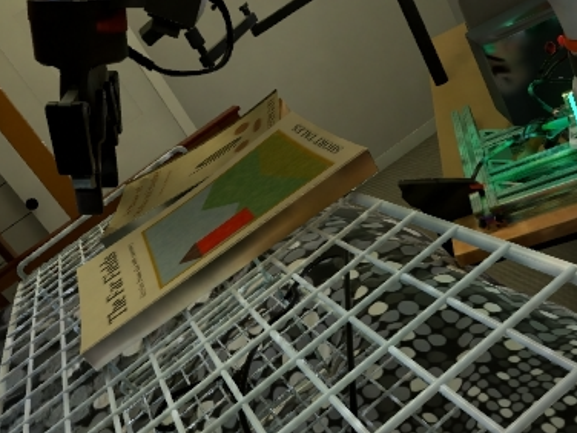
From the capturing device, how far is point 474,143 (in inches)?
41.83

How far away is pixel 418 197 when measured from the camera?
3.111 feet

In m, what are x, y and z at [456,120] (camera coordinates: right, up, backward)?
(0.335, 0.194, -1.182)

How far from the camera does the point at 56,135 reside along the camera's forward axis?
39.5cm

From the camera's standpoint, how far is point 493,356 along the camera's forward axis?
648 millimetres

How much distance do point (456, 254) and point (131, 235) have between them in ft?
2.038

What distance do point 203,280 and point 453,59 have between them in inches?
58.40

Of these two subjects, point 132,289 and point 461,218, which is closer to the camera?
point 132,289

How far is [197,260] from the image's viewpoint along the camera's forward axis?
304 mm

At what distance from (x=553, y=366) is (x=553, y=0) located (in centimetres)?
46.9

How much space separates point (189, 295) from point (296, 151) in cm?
11.7

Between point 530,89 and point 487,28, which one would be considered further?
point 487,28

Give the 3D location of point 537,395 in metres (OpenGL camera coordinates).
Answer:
(0.243, -0.177, -0.582)

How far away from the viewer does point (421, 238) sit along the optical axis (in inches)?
43.02

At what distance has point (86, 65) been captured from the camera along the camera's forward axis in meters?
0.407

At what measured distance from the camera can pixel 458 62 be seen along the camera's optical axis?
1.574 meters

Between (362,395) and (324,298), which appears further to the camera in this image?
(362,395)
